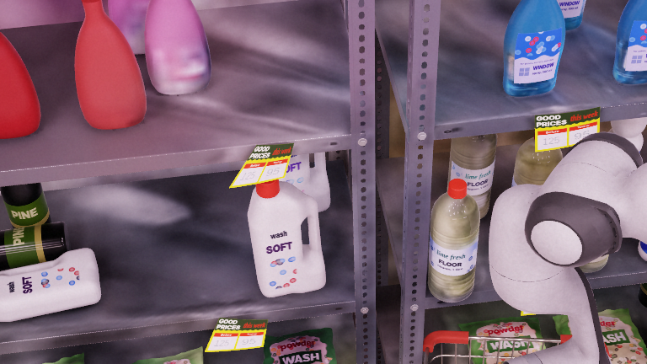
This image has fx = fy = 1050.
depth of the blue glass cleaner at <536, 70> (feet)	5
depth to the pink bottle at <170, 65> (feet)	5
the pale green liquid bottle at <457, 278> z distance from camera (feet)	6
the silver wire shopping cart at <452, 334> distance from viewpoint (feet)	6
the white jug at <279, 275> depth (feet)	6
